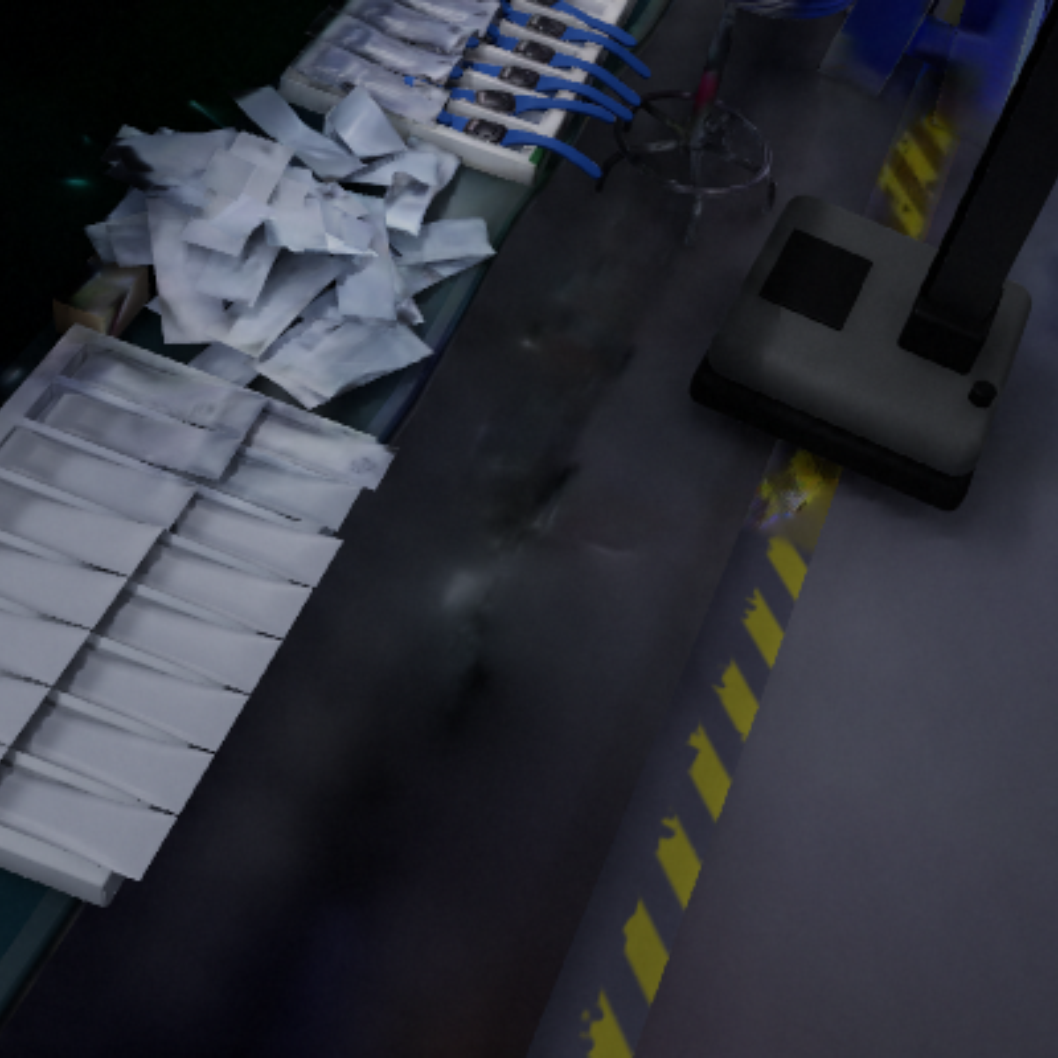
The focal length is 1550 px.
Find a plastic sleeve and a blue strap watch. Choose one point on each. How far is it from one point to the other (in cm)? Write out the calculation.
Plastic sleeve: at (353, 38), depth ~ 176.4 cm
Blue strap watch: at (530, 22), depth ~ 190.0 cm
Difference in the image plane ~ 20.0 cm
Depth difference = 190.0 - 176.4 = 13.6 cm
Total distance = sqrt(difference in the image plane**2 + depth difference**2) = sqrt(20.0**2 + 13.6**2) = 24.2 cm
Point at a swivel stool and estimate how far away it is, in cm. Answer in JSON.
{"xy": [694, 141], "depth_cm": 291.0}
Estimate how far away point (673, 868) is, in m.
2.085
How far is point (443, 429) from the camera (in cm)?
248.3
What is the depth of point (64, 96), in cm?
166.9
